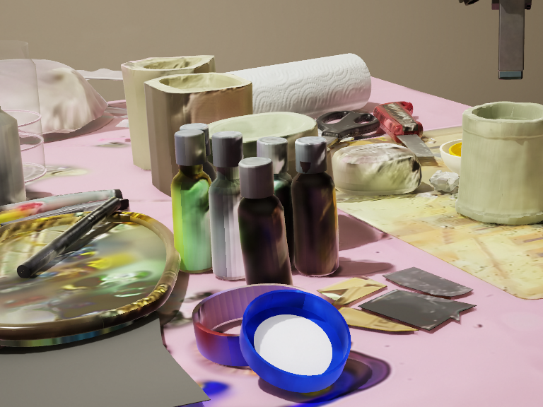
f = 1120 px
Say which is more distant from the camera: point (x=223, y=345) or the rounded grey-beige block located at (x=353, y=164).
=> I'd go with the rounded grey-beige block located at (x=353, y=164).
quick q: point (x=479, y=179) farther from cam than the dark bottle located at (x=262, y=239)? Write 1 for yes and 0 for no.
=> 1
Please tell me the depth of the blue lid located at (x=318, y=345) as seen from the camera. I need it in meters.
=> Looks like 0.593 meters.
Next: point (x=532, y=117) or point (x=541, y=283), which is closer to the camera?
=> Point (x=541, y=283) is nearer.
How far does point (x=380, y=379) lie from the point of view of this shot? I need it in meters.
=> Somewhere near 0.586 meters.
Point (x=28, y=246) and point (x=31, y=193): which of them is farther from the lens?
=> That would be point (x=31, y=193).
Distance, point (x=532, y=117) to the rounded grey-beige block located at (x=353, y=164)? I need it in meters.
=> approx 0.146 meters
